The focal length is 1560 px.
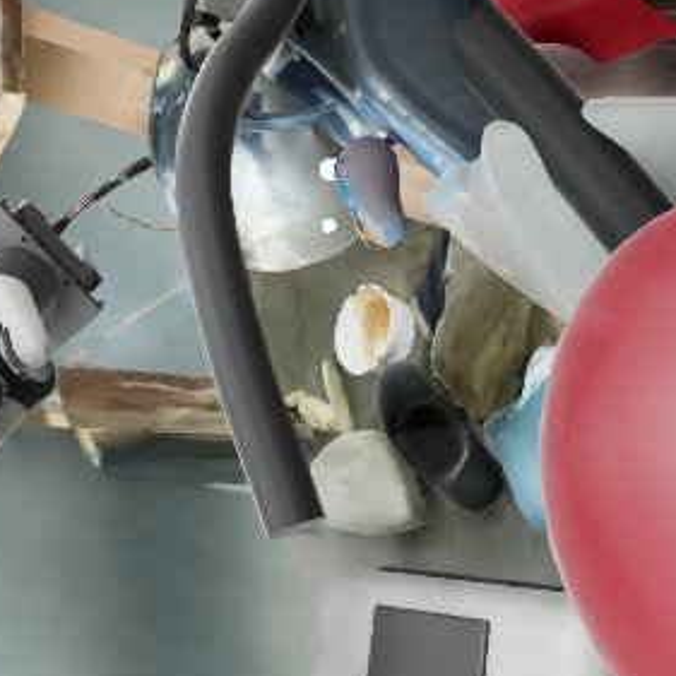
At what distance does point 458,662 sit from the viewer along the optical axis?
174.9 centimetres

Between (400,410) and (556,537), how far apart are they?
1.451 m

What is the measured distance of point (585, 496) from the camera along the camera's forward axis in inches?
25.03

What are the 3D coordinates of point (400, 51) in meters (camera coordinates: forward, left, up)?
(0.854, -0.034, 0.158)

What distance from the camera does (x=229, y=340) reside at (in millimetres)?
606

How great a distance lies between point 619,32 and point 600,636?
1.955 ft

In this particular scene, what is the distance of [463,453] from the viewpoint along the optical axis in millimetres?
2073

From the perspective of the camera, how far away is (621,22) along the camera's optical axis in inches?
43.89

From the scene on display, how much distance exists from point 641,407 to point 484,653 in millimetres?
1160

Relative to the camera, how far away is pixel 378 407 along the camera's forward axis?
2.164 metres

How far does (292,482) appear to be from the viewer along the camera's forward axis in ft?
1.943

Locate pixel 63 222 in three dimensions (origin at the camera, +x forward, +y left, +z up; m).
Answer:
(1.204, 0.208, 0.089)

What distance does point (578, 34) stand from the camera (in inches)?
44.53

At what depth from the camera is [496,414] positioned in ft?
6.616

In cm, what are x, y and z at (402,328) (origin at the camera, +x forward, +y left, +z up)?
(221.4, -9.3, 1.4)

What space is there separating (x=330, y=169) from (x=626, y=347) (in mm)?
375
